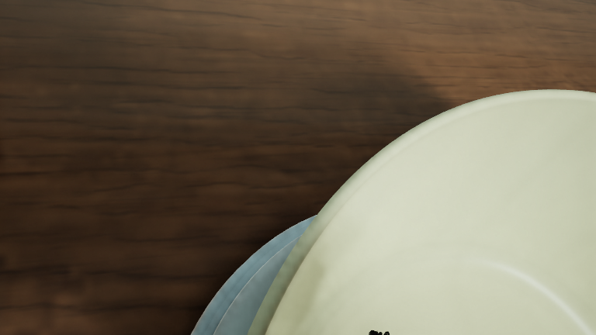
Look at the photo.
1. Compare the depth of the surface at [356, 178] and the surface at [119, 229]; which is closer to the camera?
It's the surface at [356, 178].
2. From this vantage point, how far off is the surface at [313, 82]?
20.6 cm.
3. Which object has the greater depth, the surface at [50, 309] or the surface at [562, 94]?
The surface at [50, 309], I'd say.
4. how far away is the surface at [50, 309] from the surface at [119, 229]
About 3.2 cm, straight-line.
